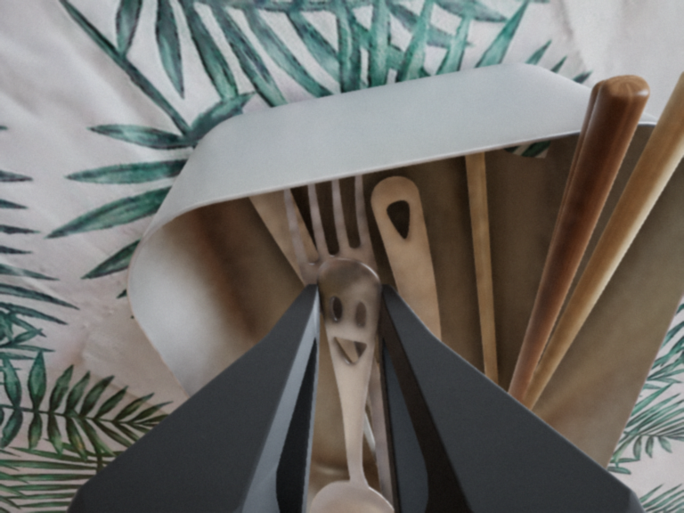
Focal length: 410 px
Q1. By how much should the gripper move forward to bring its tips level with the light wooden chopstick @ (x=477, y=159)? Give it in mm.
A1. 32 mm.

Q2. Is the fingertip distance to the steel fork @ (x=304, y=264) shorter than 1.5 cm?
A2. No.

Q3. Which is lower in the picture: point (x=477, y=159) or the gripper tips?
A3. The gripper tips.

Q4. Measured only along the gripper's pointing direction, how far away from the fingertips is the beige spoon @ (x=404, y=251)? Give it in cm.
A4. 2.2 cm.

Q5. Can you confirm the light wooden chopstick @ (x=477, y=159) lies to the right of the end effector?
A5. Yes.

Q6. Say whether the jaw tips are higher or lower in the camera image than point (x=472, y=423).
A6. Higher.

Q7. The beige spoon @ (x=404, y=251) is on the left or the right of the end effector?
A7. Right.

